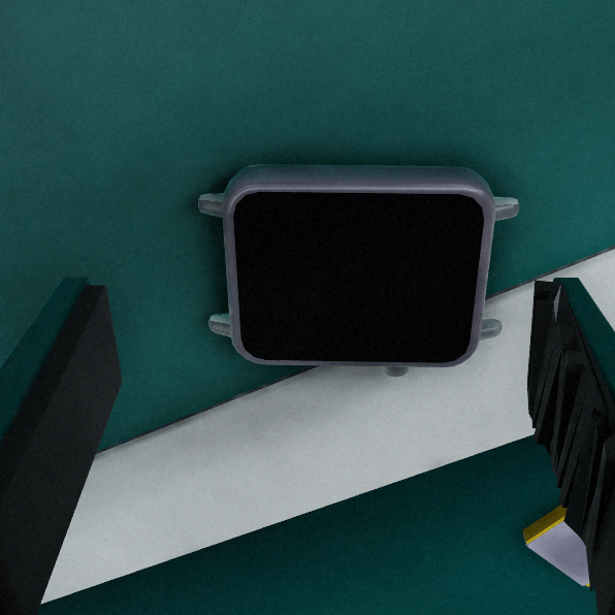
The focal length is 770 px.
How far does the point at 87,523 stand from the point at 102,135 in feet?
0.324

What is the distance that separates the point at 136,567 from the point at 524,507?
0.319ft

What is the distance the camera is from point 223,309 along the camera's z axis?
0.157 meters

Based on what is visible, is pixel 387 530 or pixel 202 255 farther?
pixel 387 530

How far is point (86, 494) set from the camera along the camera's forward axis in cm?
18.5

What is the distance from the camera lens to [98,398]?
0.379 feet

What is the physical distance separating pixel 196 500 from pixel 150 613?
4.9 cm

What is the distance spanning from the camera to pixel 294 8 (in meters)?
0.126

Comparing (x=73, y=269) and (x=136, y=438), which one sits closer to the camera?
(x=73, y=269)

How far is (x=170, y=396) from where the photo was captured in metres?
0.170

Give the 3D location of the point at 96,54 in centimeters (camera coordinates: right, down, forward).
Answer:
(-3.6, -4.3, 13.2)

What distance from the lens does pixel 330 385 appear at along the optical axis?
16.5 cm

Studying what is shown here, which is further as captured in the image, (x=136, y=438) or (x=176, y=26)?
(x=136, y=438)

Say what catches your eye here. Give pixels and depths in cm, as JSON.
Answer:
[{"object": "watch module", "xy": [371, 269], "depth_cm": 14.0}]

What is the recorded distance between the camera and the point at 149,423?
174 mm

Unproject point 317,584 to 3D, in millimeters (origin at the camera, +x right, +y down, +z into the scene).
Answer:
(3, 72, 203)

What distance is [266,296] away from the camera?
0.143m
